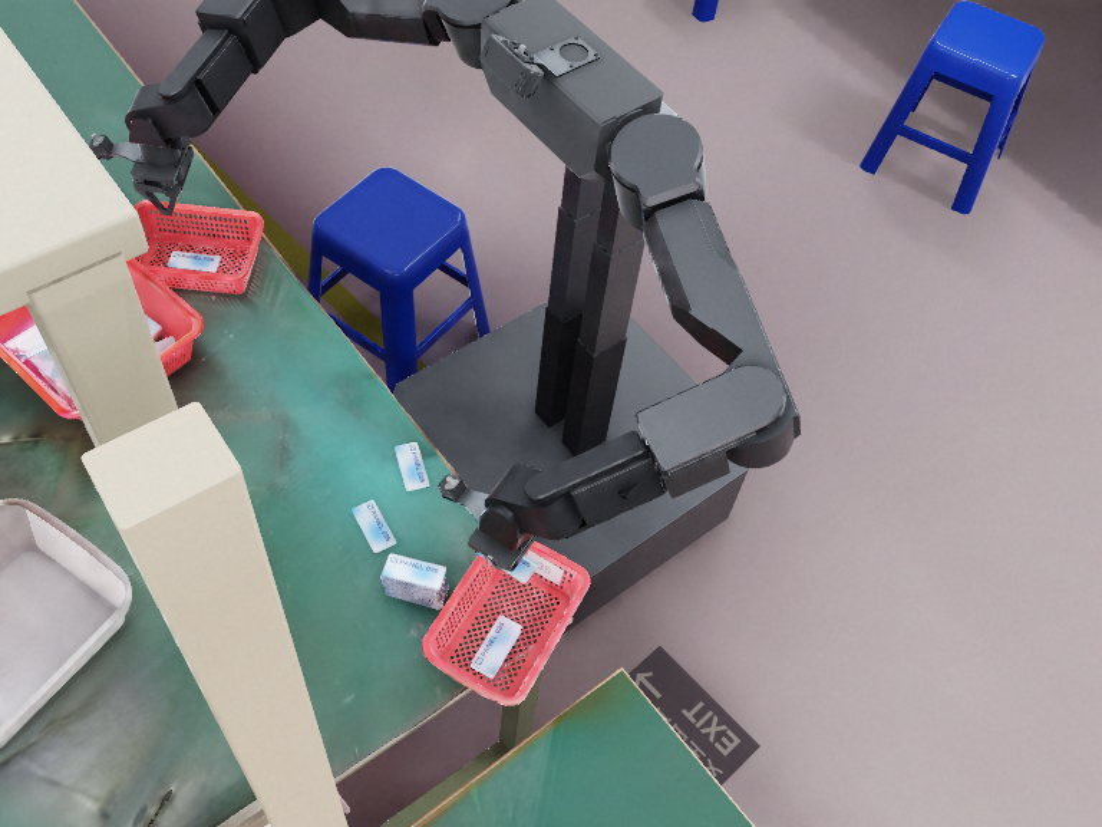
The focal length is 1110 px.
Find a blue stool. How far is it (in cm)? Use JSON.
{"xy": [411, 230], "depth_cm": 238.5}
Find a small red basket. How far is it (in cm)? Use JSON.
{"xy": [553, 626], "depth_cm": 155.9}
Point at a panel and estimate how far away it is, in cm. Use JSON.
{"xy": [378, 539], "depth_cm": 161.6}
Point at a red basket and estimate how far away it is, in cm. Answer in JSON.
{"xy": [234, 280], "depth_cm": 180.1}
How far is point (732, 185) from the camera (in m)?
3.15
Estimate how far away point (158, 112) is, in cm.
158.5
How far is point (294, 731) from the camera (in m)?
0.80
